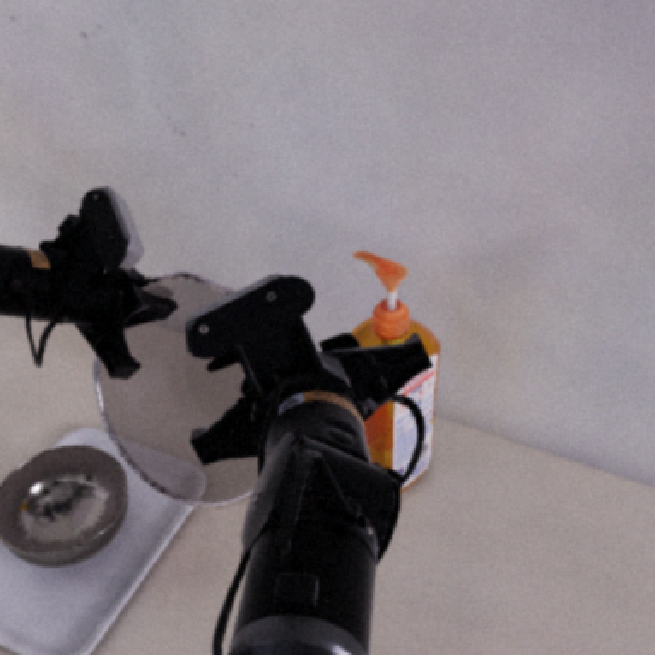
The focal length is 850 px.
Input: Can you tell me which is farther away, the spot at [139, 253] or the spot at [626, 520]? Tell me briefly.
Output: The spot at [626, 520] is deeper.
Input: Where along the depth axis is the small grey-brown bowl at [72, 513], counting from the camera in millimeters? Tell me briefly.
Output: The depth is 908 millimetres.
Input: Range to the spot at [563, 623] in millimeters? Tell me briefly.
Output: Roughly 820 millimetres from the viewpoint.
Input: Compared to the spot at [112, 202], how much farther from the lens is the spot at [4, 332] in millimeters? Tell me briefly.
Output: 469 millimetres.
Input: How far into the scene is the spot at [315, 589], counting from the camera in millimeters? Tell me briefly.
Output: Looks like 331 millimetres.
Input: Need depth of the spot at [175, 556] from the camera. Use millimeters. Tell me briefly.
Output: 892 millimetres from the camera.
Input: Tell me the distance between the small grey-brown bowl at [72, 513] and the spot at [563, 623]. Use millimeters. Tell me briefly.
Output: Best guess: 516 millimetres.
